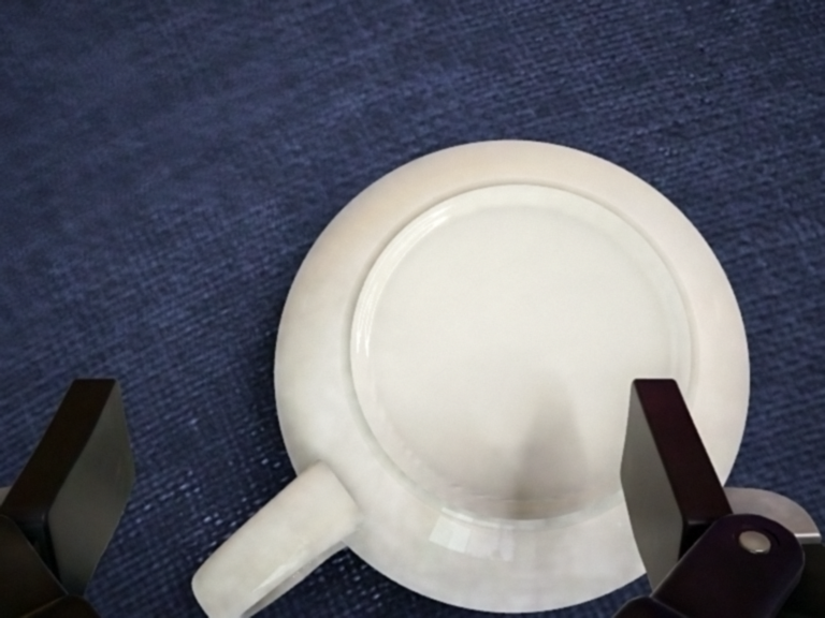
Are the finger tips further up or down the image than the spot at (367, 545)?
Up.
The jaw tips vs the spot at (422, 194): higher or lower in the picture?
Lower.
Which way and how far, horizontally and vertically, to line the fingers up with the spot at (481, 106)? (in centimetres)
Right 2.9cm, up 0.5cm.
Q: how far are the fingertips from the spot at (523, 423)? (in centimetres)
4.1cm.
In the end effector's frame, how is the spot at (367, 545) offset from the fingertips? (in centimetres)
Left 0.3cm, down 5.3cm, forward 1.5cm.
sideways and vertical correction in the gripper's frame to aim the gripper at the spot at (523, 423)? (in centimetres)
Right 3.0cm, down 2.2cm.
